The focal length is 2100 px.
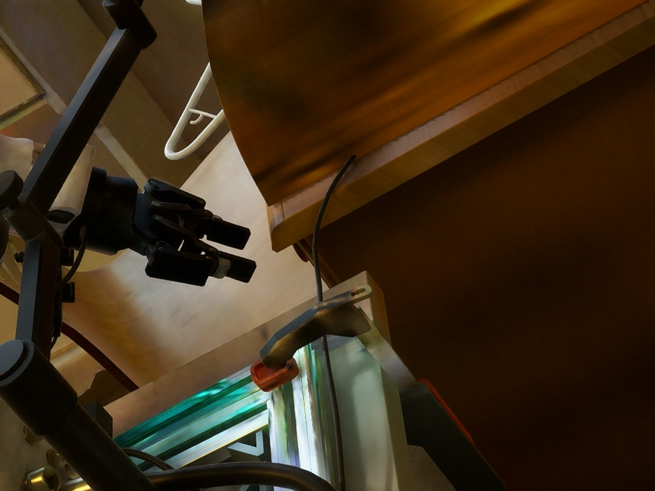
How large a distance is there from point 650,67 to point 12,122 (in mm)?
1298

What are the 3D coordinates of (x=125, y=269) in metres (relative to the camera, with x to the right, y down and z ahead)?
(-0.250, 0.030, 2.600)

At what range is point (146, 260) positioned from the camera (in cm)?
259.2

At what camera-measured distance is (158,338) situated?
2.470 metres

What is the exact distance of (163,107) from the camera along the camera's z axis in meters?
3.290

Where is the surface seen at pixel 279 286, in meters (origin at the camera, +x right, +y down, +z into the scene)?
(-0.055, 0.046, 2.400)

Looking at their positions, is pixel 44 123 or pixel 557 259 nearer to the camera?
pixel 557 259

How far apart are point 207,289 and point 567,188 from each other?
0.751 m

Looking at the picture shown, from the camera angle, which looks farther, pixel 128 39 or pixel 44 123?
pixel 44 123

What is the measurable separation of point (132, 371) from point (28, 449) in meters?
0.811

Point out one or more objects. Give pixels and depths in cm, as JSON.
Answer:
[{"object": "white hanger", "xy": [203, 136], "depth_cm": 196.5}]

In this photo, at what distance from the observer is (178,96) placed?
3281 millimetres

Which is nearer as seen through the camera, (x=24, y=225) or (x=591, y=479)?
(x=24, y=225)

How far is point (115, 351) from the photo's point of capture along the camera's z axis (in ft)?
7.974

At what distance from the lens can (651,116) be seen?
1792 millimetres

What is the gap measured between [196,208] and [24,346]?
0.543 m

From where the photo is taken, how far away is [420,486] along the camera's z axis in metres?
2.695

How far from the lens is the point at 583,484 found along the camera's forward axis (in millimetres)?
2034
